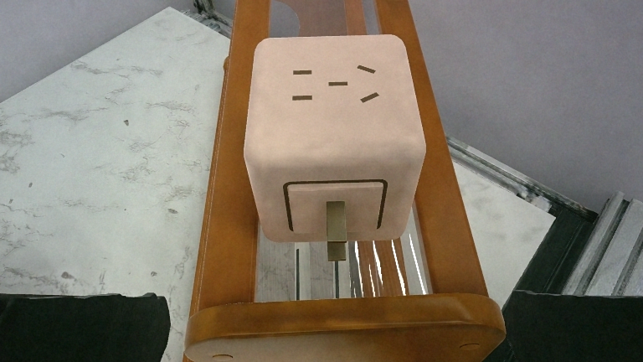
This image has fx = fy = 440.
Distance between the spot at pixel (198,288) and the beige socket cube at (305,178) please
Measure in cm. Answer in JSON. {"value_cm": 19.7}
Estimate how far from the lens the spot at pixel (6,256) is. Measure in cm. Answer in JSON. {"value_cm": 50.3}
Of the spot at pixel (198,288) and the spot at pixel (381,100), which lies nearer to the camera? Answer in JSON. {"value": "spot at pixel (381,100)"}
I want to know how far the spot at pixel (49,210) is from the camera. Measure in cm. Answer in JSON. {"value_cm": 53.9}
I'd like the distance from the camera to the beige socket cube at (305,178). Measure in cm. Answer in JSON. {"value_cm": 14.1}
